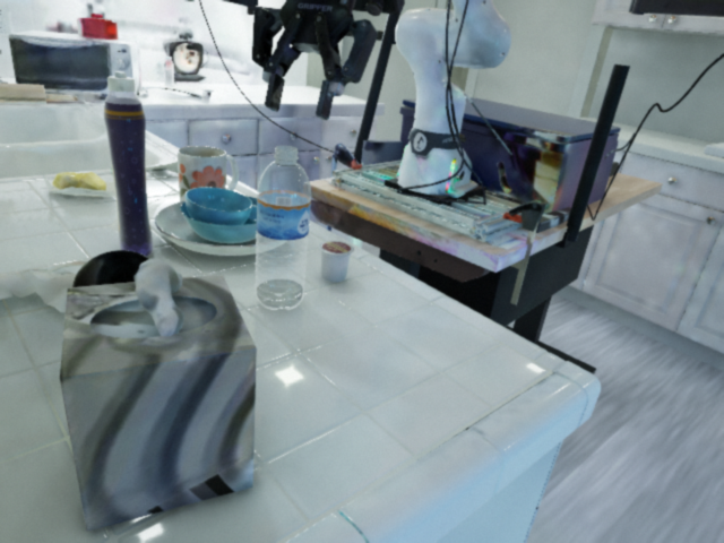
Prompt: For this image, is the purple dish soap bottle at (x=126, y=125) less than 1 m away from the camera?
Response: Yes.

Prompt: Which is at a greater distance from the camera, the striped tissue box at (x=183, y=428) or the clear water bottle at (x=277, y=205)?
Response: The clear water bottle.

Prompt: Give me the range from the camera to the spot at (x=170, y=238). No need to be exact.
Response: About 0.73 m.

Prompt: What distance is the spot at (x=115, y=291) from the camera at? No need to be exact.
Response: About 0.38 m.

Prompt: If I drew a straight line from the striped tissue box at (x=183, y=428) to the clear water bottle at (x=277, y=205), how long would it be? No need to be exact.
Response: About 0.29 m.

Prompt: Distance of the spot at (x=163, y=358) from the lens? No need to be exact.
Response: About 0.31 m.

